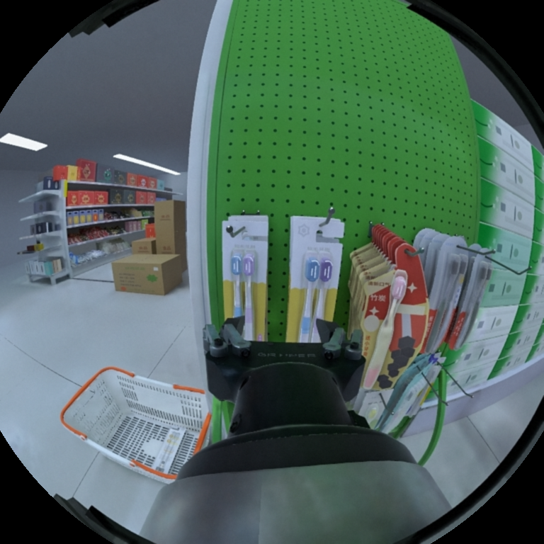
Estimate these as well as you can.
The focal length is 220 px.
When the green pegboard rack at (351, 120) and the white shopping basket at (139, 438) are compared by distance to the camera, the closer is the green pegboard rack.
The depth at point (474, 244) is 28.7 cm.
The distance from the camera to point (507, 218) comes out to 35.8 cm.
Between point (443, 396) and point (384, 383), the one more in the foreground is point (384, 383).
From the camera, point (108, 376) is more distant than point (458, 291) by 33.5 cm.
The Euclidean distance from the white shopping basket at (139, 438) to the green pegboard rack at (351, 120) measures 116.1 cm.
The real-world distance between point (256, 396) and point (474, 244) is approximately 46.2 cm.
The distance between the lens and point (256, 396) is 6.8 cm.
